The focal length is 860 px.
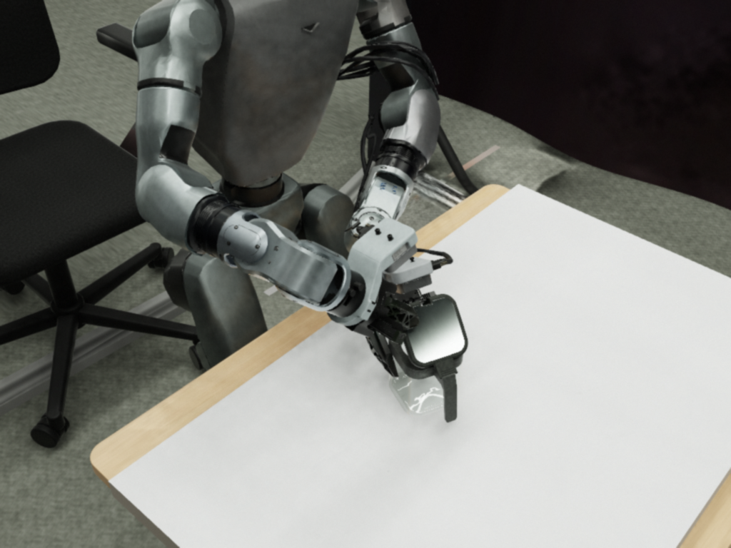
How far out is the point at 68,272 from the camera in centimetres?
192.8

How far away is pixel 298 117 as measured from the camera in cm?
110.9

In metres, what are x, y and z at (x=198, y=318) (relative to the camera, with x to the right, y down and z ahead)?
(-0.234, 0.063, 1.199)

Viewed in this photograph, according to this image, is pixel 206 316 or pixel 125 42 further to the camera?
pixel 125 42

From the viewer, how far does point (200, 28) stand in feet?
3.001

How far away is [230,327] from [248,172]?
22.1 centimetres

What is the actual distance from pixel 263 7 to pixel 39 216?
908 mm

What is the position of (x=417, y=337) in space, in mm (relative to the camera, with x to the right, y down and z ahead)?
(58, 71, 957)

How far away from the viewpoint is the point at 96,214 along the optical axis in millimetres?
1683

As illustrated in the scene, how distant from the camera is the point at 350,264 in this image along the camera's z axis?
881 millimetres

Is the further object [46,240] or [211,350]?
[46,240]

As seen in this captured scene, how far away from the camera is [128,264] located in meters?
2.145

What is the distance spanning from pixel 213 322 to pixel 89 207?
644mm

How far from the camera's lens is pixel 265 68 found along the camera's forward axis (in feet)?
3.267

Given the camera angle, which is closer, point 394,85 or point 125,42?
point 394,85

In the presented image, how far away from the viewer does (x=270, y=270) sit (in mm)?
813
